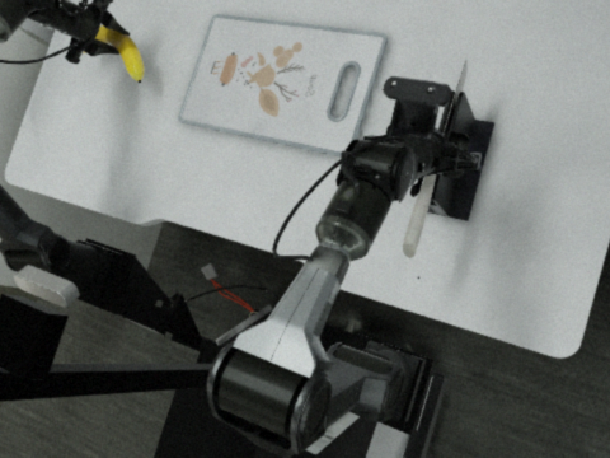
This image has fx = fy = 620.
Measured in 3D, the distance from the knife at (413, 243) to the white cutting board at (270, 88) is 0.454 metres.
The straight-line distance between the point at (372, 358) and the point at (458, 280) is 0.227 metres.
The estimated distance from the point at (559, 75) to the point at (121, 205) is 0.815 metres.
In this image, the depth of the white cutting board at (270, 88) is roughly 1.128 metres.
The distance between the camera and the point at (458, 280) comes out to 0.945 metres.
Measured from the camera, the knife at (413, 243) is 0.831 metres away.
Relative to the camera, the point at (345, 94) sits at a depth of 1.079 metres.
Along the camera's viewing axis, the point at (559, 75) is 0.947 metres out.
